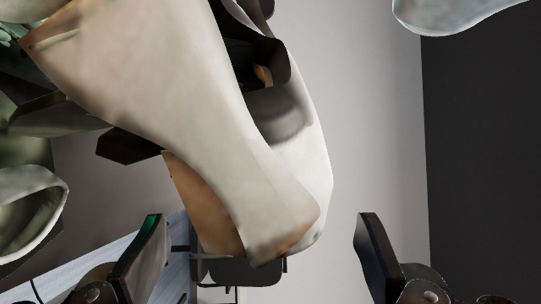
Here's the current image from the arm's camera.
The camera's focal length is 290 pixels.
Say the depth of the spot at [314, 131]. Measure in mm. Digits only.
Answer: 164
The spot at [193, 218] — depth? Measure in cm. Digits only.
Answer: 13.5
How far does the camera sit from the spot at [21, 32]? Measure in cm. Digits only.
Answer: 17.6
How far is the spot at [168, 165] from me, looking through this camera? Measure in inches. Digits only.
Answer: 4.6
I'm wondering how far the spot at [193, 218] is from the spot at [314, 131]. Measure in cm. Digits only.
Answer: 8.1
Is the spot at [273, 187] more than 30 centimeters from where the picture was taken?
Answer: no
